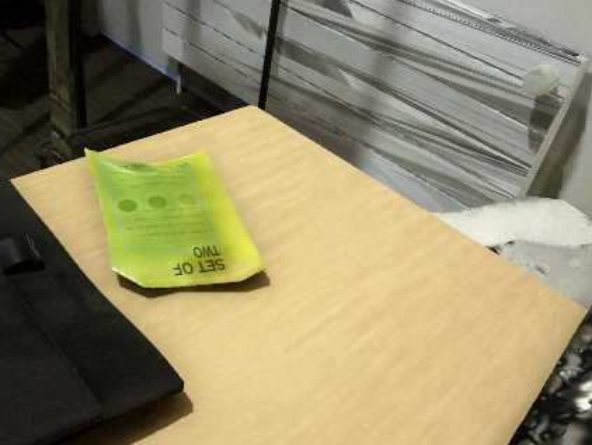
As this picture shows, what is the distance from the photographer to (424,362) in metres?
0.239

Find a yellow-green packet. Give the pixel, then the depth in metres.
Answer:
(162, 228), 0.266 metres

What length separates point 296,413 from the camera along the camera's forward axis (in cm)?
21.0

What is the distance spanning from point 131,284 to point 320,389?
0.287 ft

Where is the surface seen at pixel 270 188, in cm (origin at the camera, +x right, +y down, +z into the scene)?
(-1.3, -1.7, 31.8)

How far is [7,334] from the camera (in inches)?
7.64

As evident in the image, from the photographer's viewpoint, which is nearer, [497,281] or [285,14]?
[497,281]

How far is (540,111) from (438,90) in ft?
0.753

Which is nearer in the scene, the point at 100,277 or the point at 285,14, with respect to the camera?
the point at 100,277

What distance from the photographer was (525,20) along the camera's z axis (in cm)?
127.5

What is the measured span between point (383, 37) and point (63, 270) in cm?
128.1

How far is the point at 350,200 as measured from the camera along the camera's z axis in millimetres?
323

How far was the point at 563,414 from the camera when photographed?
0.689 feet

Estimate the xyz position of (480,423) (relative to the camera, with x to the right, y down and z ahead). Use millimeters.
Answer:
(67, 73, 220)

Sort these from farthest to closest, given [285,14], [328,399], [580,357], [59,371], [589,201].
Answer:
[285,14] > [589,201] > [580,357] > [328,399] > [59,371]

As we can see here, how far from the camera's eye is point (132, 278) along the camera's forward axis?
0.240 metres

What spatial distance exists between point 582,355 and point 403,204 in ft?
0.397

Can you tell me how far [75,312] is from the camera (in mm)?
217
